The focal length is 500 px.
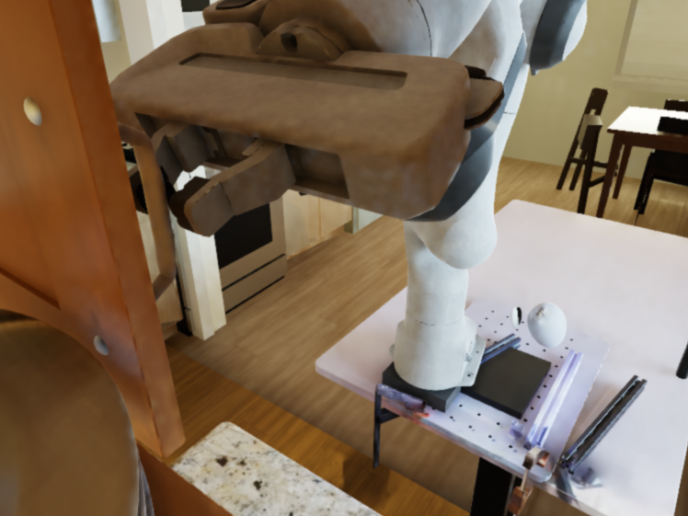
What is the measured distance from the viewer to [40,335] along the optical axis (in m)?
0.198

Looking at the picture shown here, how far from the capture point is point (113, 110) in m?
0.159

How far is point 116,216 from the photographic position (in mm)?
170

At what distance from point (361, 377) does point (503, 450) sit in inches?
12.47

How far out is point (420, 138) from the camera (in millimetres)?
182

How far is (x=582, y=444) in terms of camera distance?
34.50 inches

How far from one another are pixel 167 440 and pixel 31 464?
0.075 metres

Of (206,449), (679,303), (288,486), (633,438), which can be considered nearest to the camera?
(288,486)

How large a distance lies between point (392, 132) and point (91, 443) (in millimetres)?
143

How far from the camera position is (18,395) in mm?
173

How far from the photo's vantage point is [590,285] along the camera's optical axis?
139.5 centimetres

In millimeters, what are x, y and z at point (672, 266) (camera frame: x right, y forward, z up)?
(972, 1489, -24)

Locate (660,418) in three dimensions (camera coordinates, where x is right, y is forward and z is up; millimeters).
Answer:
(607, 966, -308)

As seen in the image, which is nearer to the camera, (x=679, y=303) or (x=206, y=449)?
(x=206, y=449)

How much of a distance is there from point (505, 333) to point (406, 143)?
1.090m

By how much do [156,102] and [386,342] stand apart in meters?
0.984

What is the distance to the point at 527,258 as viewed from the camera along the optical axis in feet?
5.027

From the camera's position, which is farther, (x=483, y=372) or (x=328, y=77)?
(x=483, y=372)

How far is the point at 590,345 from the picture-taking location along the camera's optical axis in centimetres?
114.6

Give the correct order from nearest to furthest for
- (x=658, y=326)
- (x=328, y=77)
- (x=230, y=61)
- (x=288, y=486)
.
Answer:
1. (x=328, y=77)
2. (x=230, y=61)
3. (x=288, y=486)
4. (x=658, y=326)

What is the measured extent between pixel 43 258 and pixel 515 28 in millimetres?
443

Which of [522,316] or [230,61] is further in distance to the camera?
[522,316]

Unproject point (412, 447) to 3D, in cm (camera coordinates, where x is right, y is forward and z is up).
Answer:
(27.1, 198.7, -74.7)
